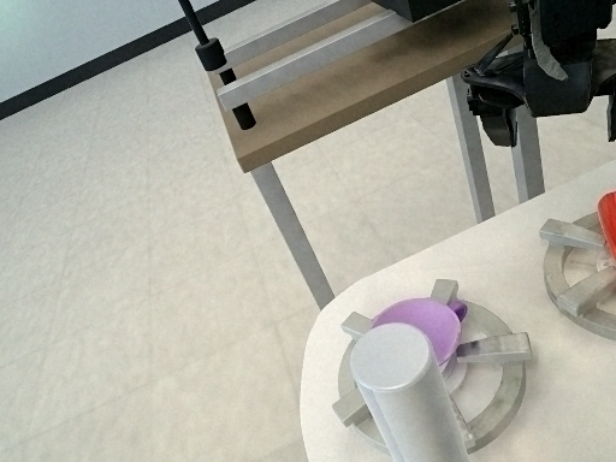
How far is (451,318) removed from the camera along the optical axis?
35.7cm

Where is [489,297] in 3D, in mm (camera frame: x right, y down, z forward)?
(140, 52, 414)

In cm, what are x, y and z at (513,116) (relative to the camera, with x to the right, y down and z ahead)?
(12.6, -7.0, 32.8)

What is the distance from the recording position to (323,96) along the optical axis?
0.57 metres

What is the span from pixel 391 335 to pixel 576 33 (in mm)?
167

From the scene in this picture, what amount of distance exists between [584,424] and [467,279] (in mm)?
144

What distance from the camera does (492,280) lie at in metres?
0.42

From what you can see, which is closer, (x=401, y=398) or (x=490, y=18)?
(x=401, y=398)

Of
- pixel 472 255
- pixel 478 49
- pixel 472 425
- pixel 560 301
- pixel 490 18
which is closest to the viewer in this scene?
pixel 472 425

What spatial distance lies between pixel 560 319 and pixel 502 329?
0.137 feet

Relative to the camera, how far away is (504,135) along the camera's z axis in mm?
333

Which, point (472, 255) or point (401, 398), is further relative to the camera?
point (472, 255)

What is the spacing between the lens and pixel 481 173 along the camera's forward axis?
1.02 metres

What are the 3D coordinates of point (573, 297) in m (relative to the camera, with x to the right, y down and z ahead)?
(0.177, 0.045, 0.357)

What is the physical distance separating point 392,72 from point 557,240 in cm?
24.6

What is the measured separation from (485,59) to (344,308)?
0.26 meters

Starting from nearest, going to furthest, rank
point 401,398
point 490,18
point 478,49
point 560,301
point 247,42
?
1. point 401,398
2. point 560,301
3. point 478,49
4. point 490,18
5. point 247,42

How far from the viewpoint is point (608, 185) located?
18.10 inches

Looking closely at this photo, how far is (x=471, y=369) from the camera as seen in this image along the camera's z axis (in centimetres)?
36.9

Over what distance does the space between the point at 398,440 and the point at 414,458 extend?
0.01 metres

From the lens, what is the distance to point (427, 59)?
0.55m

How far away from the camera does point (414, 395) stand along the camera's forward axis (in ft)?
0.47

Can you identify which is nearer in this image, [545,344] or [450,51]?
[545,344]
